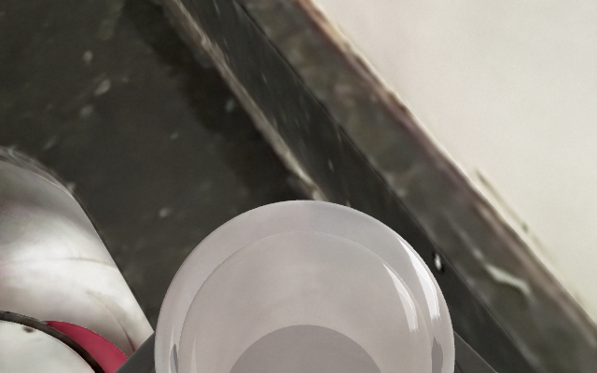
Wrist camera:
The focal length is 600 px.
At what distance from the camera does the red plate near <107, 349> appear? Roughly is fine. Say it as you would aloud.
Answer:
Thirty-nine centimetres
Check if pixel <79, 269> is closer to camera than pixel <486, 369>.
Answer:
No
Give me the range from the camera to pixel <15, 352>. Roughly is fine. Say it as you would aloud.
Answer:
Thirty-seven centimetres
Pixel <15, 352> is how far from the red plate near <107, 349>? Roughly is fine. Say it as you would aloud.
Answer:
Six centimetres
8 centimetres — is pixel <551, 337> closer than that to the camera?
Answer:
No
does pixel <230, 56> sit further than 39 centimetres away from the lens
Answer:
No
